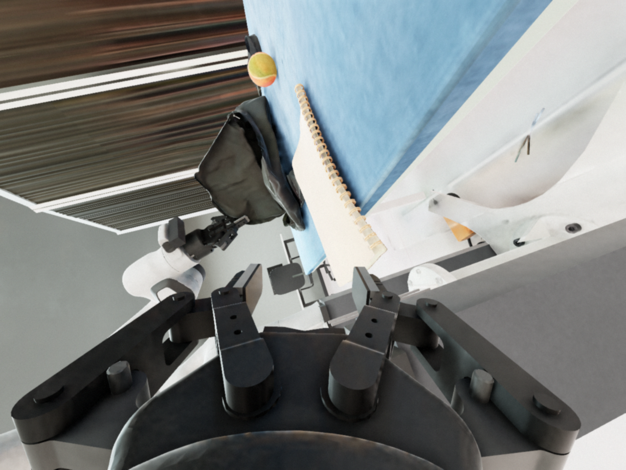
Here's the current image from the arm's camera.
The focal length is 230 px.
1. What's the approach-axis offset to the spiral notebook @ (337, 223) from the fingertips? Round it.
4 in.
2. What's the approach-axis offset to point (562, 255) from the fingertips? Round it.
6 in.
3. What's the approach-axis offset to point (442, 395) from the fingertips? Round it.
1 in.
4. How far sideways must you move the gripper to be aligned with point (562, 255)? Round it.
Right 14 in.
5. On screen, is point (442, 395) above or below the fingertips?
Below.
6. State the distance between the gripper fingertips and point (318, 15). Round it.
8 in.
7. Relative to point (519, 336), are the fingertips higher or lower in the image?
Higher.
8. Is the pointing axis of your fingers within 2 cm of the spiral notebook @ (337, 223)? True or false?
False.
